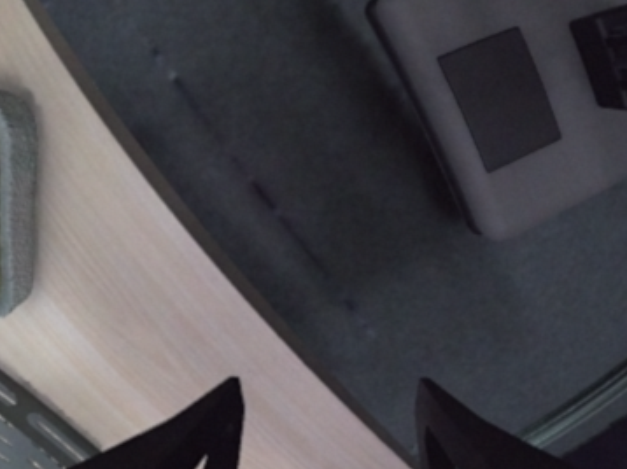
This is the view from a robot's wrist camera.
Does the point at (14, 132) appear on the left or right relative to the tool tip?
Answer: Left
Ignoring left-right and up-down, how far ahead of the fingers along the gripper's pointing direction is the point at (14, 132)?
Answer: 6.7 cm
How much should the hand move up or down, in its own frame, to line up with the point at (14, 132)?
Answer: Up 8.6 cm
